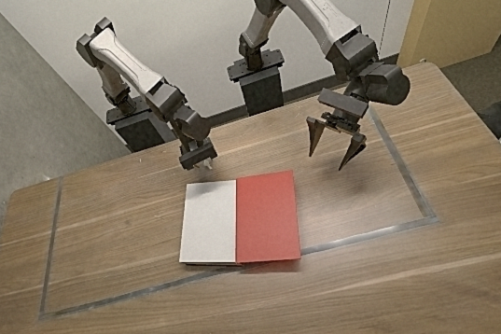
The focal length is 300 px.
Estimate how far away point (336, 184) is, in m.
0.775
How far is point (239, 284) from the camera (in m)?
0.723
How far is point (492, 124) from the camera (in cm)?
126.0
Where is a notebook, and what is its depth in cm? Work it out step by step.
Pixel: (212, 239)
Edges: (182, 229), (296, 214)
Apparent span = √((296 − 182)² + (229 − 214)²) = 115 px
Actual span ≈ 29.9 cm
Distance from the camera = focal length × actual span / apparent span = 300 × 29.9 / 115 = 78.0 cm
